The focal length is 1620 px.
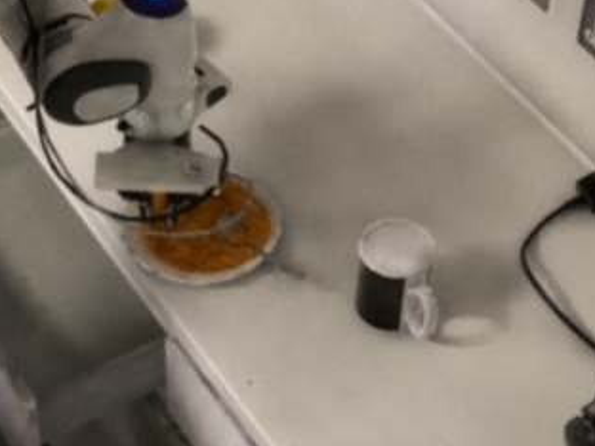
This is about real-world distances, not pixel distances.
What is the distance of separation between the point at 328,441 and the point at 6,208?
69.6 centimetres

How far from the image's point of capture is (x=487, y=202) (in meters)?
2.01

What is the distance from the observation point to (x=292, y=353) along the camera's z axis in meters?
1.84

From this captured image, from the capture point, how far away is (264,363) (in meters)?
1.83

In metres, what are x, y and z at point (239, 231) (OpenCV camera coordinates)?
(-0.068, 0.010, 1.943)

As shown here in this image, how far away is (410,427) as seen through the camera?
1.78m

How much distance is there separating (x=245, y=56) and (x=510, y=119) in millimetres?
368

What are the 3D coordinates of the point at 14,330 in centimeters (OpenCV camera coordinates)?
(-35.7, 13.5, 210.6)

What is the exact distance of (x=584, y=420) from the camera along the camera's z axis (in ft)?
4.86

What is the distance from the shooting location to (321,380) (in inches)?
71.56

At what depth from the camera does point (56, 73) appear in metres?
1.66

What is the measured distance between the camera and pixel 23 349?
2.09 meters

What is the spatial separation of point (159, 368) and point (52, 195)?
0.36 meters
